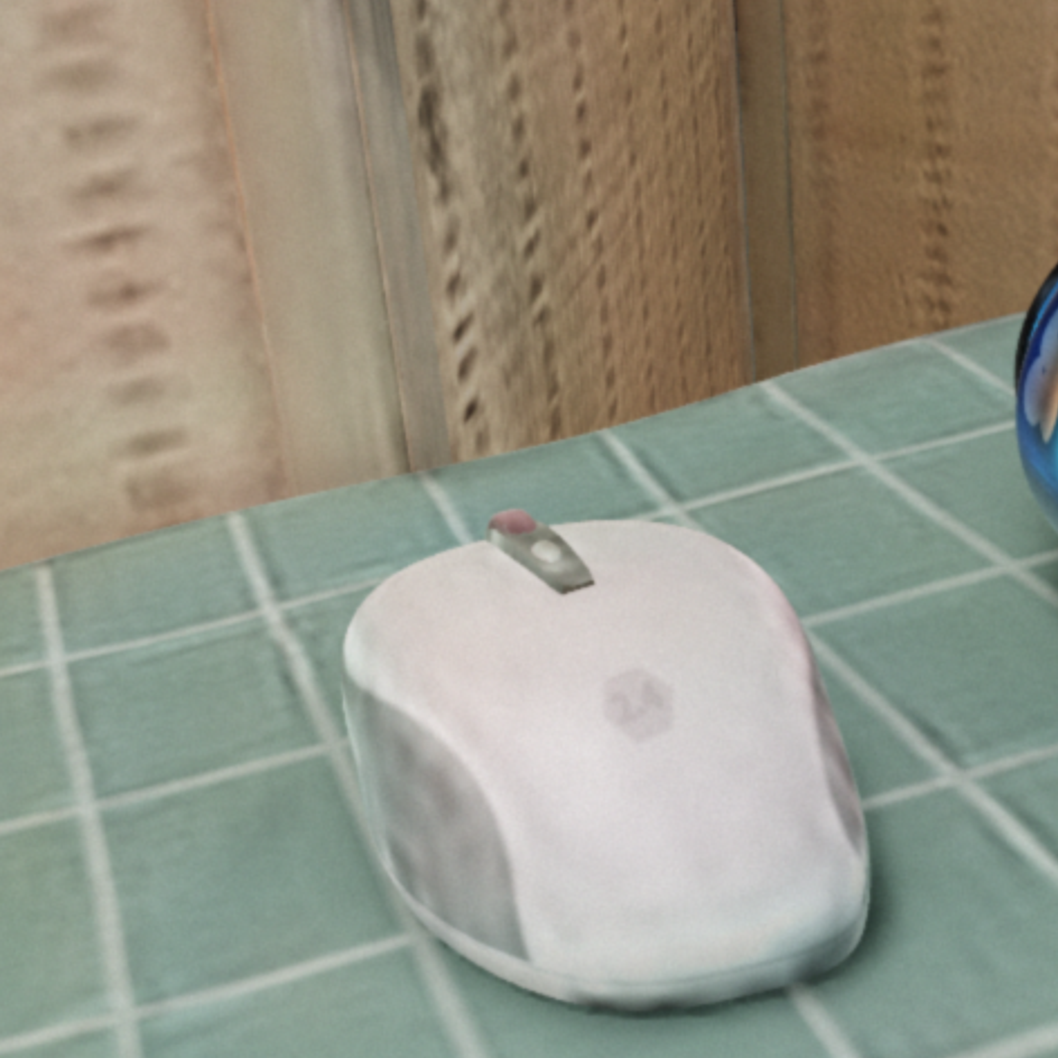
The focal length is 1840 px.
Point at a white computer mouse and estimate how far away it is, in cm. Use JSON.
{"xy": [539, 736], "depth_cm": 21.8}
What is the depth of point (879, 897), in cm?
22.9
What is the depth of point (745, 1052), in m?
0.21
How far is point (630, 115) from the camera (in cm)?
60.9
